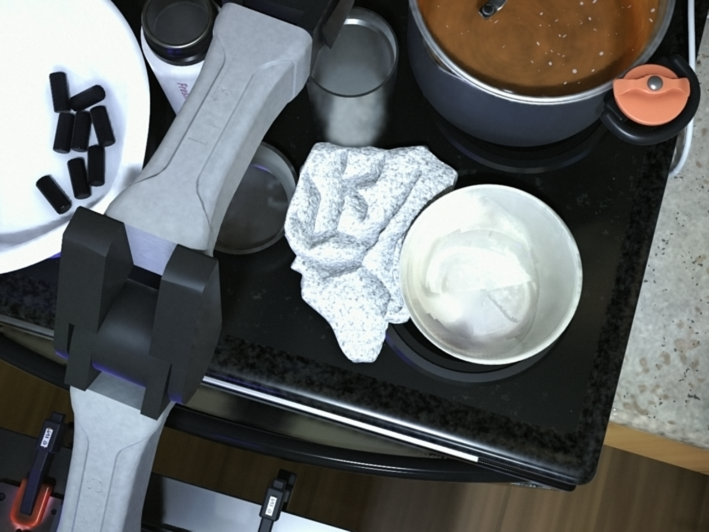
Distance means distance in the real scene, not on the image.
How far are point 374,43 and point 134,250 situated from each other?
0.321m

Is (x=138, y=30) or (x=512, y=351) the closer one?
(x=512, y=351)

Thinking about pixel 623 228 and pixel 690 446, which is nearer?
pixel 623 228

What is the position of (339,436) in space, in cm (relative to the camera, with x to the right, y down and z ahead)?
(-1.6, 17.4, 104.5)

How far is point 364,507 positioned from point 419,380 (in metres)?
0.919

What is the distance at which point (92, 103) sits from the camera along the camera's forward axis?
96.2cm

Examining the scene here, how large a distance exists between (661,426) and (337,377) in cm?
31.8

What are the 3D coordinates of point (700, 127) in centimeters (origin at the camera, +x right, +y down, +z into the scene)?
(35.4, -14.2, 104.1)

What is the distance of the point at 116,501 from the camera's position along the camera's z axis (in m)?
0.705

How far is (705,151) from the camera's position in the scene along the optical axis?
40.79 inches

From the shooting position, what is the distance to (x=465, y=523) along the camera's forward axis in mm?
1797

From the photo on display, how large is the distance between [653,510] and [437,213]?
3.675 ft

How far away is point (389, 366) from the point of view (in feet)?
3.109

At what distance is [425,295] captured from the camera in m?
0.924

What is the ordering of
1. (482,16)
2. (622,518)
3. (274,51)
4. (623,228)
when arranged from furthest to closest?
(622,518), (623,228), (482,16), (274,51)

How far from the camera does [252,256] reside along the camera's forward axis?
3.181 ft

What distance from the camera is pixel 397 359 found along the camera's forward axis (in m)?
0.949
